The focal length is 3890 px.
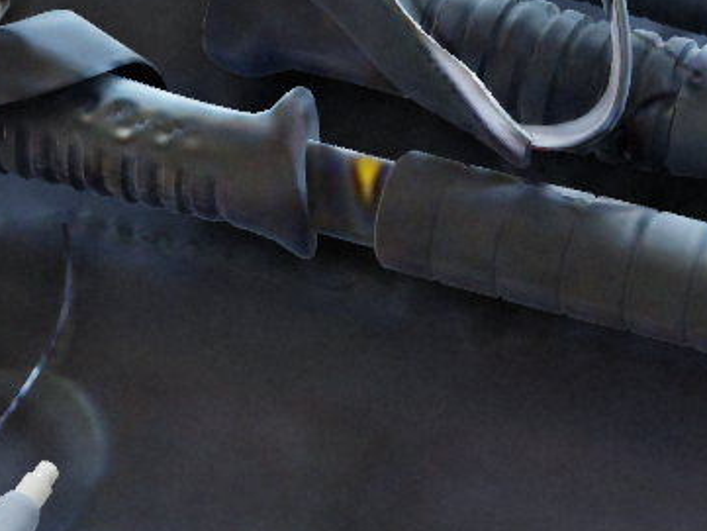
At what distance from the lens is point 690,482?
0.734 meters

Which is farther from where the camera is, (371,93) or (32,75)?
(371,93)

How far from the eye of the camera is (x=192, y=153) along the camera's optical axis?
0.762 metres

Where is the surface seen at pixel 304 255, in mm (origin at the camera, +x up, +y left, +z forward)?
(2, 10, 765)

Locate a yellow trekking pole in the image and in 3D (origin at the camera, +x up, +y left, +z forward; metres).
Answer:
[478, 238], at (0.005, -0.024, 0.745)

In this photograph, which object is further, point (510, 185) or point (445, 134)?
point (445, 134)

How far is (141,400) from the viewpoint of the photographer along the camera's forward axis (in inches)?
29.84

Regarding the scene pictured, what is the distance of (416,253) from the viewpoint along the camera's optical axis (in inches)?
29.56

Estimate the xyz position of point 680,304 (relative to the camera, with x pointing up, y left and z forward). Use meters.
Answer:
(-0.007, -0.062, 0.734)

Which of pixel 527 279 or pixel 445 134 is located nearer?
pixel 527 279

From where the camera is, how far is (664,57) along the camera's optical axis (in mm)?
768

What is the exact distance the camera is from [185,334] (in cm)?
76.8

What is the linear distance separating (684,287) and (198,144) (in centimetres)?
10.1

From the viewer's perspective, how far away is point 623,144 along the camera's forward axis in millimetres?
770

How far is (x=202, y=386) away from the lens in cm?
75.9

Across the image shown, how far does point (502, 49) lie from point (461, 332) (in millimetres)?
57

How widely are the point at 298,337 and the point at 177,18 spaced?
9.6cm

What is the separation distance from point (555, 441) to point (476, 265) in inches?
1.45
